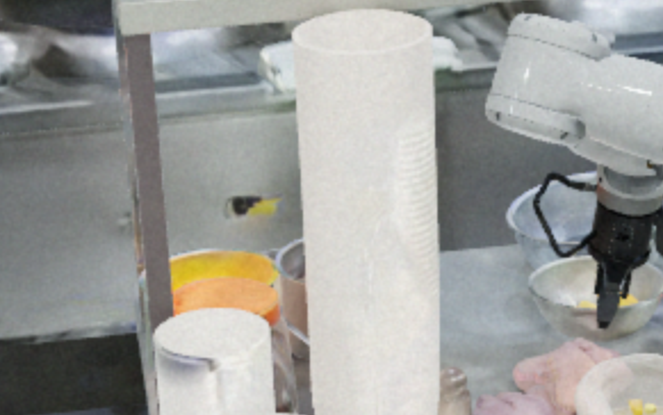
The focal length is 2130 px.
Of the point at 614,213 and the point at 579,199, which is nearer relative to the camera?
the point at 614,213

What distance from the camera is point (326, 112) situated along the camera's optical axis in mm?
2189

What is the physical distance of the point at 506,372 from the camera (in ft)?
8.644

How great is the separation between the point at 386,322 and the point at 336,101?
0.823ft

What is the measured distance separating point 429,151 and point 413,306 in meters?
0.168

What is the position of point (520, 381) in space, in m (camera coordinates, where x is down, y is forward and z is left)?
(0.211, 2.575, -0.229)

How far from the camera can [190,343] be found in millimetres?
2373

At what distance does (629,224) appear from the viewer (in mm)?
2382

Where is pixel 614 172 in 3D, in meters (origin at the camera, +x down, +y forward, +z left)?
(-0.040, 2.378, -0.316)

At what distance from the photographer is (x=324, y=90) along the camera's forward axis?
218.1 centimetres

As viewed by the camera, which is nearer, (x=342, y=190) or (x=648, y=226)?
(x=342, y=190)

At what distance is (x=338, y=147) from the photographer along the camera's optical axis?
219.8 centimetres

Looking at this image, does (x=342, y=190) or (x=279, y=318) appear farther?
(x=279, y=318)

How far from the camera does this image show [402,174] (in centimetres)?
221.5

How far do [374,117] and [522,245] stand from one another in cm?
72.9

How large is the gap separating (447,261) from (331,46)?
2.467 feet

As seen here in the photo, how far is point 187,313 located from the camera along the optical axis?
237.2 centimetres

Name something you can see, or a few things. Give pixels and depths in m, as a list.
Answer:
- translucent container (595, 397): 2.436 m
